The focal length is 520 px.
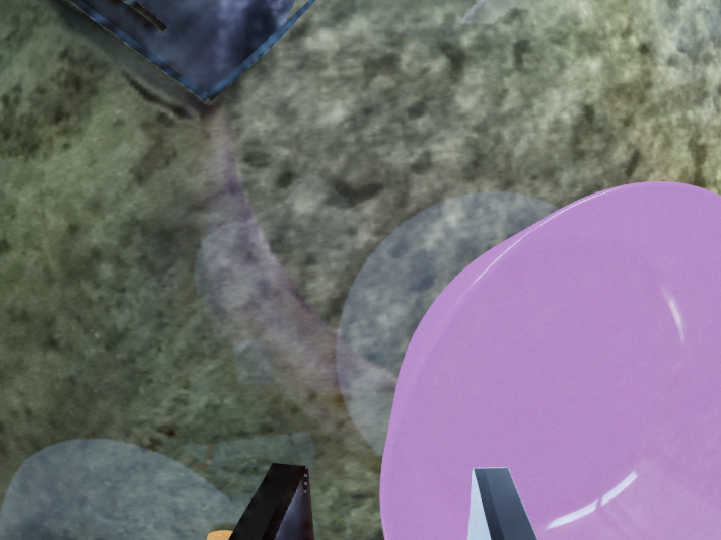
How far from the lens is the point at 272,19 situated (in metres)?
0.12

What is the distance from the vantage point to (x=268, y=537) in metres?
0.07

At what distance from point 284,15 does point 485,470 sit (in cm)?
11.7

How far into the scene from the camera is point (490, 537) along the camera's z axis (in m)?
0.07

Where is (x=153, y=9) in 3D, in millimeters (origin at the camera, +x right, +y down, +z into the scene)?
(-56, -66, 117)

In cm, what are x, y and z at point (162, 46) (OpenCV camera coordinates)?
(-5.2, -5.6, 11.8)

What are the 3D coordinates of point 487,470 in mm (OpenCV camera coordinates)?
(23, 39, 92)

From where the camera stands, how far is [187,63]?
120 mm

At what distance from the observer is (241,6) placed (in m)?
0.12

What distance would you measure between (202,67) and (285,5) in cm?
2.7

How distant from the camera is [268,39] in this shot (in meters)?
0.12

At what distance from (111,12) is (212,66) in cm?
3.4

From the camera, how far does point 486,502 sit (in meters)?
0.08

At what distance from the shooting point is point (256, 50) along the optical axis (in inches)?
4.82

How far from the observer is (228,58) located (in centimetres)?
12.1
